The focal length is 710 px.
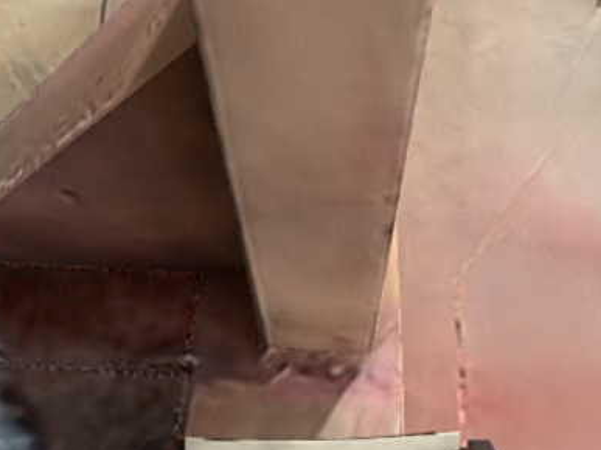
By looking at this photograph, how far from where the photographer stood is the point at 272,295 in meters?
0.153

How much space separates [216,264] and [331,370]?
41mm

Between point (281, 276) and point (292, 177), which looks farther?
point (281, 276)

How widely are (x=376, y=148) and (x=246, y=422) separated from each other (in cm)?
9.7

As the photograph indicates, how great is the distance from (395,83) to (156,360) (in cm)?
11.9

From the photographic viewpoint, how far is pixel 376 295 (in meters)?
0.148

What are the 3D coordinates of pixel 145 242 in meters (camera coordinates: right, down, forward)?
(-0.039, 0.005, 0.182)

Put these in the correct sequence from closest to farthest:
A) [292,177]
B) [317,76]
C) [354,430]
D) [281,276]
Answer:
[317,76] → [292,177] → [281,276] → [354,430]

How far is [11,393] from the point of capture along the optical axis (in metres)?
0.181

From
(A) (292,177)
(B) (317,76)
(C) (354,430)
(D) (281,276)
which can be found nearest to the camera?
(B) (317,76)

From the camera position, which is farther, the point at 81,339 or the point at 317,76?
the point at 81,339

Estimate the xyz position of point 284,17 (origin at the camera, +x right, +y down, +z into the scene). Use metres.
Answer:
(-0.002, -0.023, 0.081)

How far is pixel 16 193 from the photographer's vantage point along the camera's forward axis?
165mm

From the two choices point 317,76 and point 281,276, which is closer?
point 317,76

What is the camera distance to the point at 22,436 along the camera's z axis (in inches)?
6.93

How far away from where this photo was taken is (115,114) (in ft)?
0.442

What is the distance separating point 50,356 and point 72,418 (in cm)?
1.8

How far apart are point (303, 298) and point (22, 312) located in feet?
0.275

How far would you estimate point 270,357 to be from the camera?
182mm

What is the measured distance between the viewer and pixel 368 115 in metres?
0.095

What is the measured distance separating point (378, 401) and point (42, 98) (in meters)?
0.110

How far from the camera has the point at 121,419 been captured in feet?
0.581

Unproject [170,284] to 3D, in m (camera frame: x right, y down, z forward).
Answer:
(-0.035, 0.016, 0.194)
